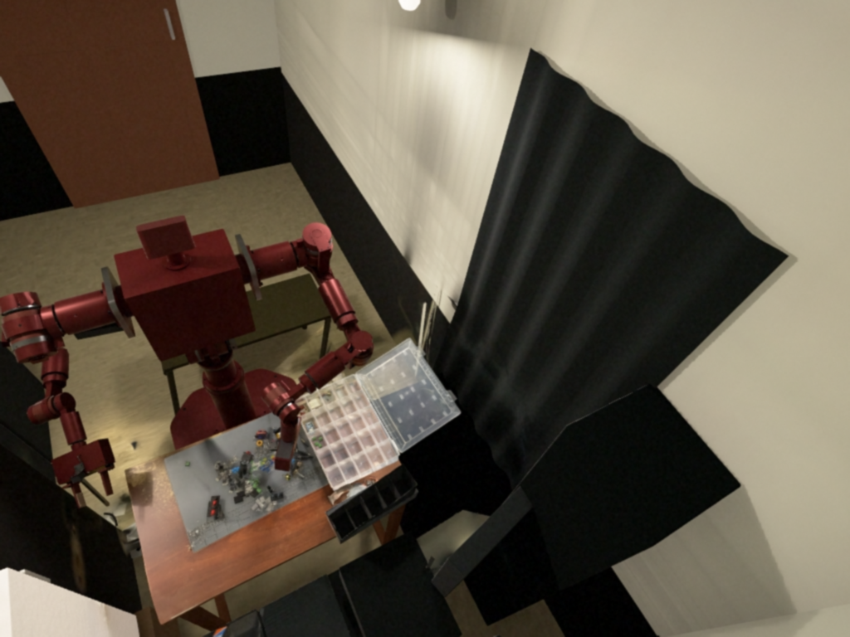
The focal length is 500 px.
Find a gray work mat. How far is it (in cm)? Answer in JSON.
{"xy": [234, 442], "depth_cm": 163.2}
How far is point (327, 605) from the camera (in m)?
1.432
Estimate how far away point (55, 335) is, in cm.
127.8
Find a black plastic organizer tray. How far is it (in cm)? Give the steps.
Location: (374, 503)
Opposite edges: (332, 528), (413, 477)
Apparent size = √((413 − 332)² + (528 − 477)²) = 96 px
Actual size ≈ 27.9 cm
Distance = focal length × actual size / apparent size = 500 × 27.9 / 96 = 145.3 cm
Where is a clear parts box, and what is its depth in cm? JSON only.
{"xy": [387, 387], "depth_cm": 175.3}
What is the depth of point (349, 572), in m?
1.493
